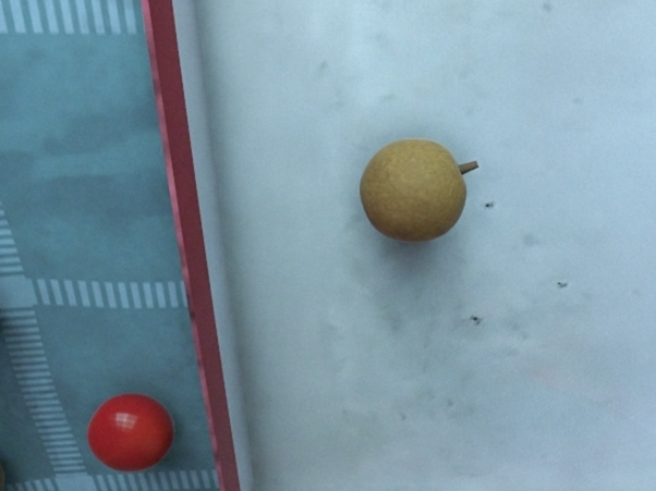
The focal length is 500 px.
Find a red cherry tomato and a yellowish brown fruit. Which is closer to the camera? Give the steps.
Red cherry tomato: at (146, 430), depth ≈ 16.7 cm
Yellowish brown fruit: at (407, 210), depth ≈ 12.3 cm
Comparison: 12.3 < 16.7
Closer to the camera: yellowish brown fruit
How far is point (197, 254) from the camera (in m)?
0.136
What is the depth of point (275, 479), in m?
0.198
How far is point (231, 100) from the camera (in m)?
0.143
